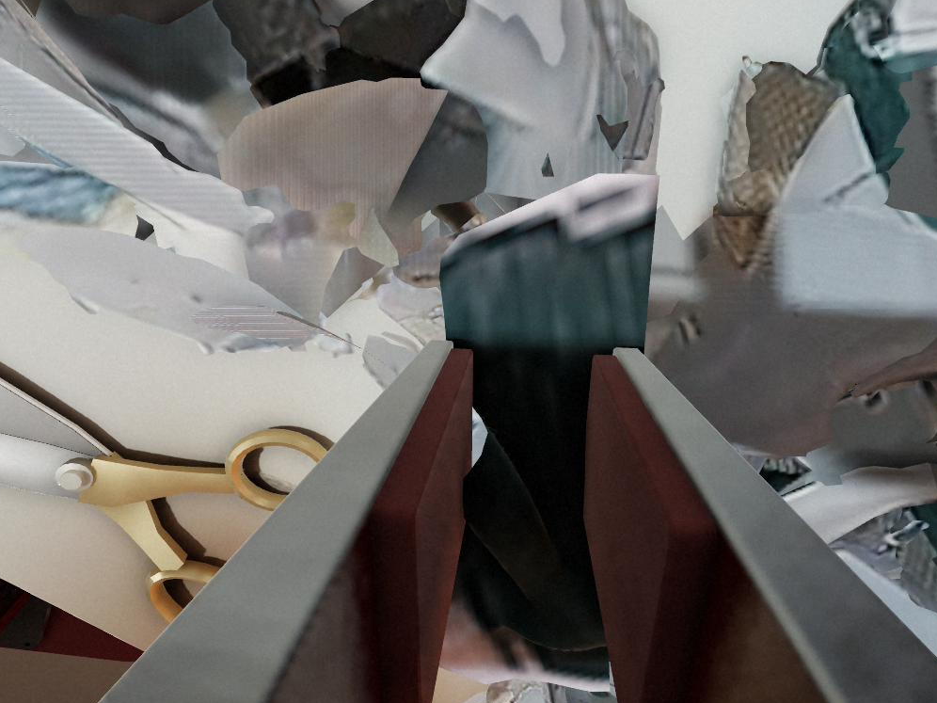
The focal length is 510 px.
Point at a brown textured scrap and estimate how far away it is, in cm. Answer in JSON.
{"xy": [765, 109], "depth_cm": 21.4}
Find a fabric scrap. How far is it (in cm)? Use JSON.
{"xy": [885, 486], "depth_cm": 21.3}
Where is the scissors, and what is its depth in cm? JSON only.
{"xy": [84, 470], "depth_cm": 18.5}
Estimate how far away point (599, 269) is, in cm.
7.5
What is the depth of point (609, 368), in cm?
6.5
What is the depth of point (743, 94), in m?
0.212
